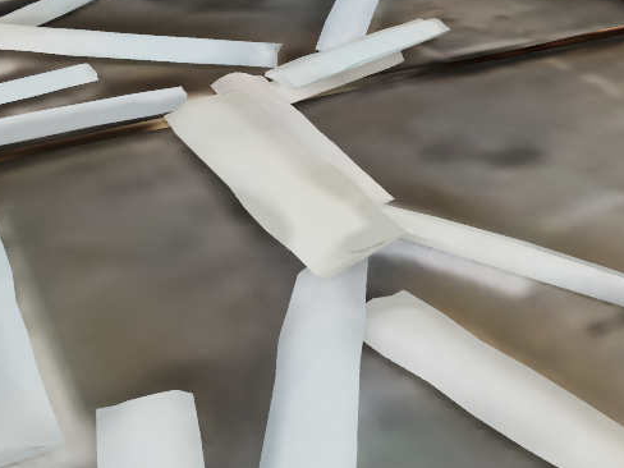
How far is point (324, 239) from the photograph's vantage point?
151 millimetres

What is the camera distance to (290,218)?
0.158 metres

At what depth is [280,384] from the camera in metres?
0.135

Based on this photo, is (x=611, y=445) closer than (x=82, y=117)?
Yes

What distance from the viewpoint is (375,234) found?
151 millimetres

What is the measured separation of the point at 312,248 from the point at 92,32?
0.106m

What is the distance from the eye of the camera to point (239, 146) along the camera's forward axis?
0.179 m

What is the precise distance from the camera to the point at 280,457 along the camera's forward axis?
0.400 feet

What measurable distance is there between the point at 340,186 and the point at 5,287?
6.0cm

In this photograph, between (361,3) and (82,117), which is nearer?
(82,117)

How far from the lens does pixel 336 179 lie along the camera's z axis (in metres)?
0.167

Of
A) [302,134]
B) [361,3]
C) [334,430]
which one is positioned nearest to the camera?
[334,430]

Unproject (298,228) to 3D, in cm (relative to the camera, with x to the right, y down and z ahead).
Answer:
(-0.2, -0.1, 15.5)

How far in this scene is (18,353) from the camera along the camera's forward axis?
0.138 metres

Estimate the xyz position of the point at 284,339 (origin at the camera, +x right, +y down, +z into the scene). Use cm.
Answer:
(-0.4, 1.7, 14.3)
